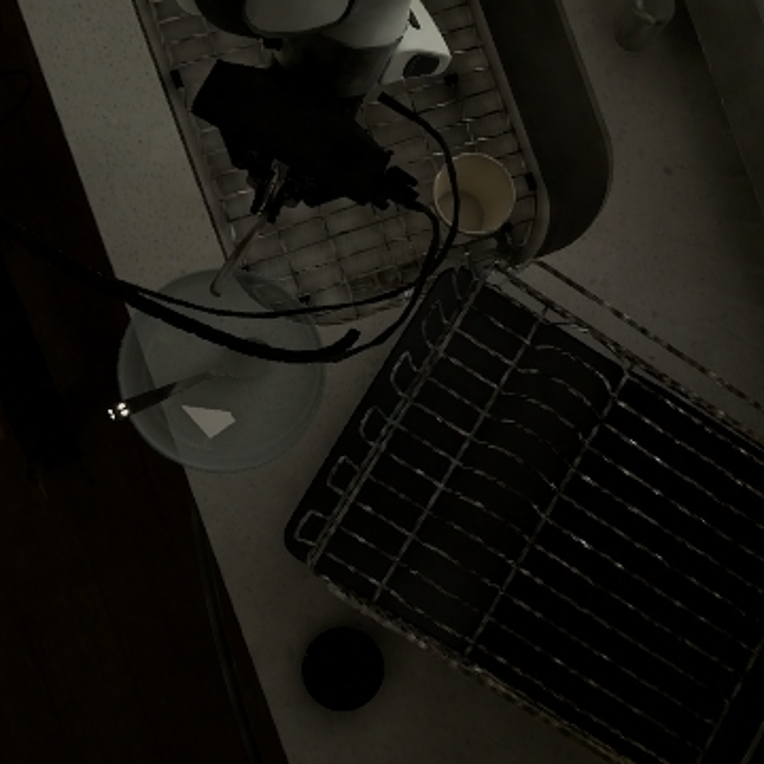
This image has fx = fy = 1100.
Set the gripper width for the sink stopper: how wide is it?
Roughly 0.076 m
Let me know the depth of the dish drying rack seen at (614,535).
Roughly 0.986 m
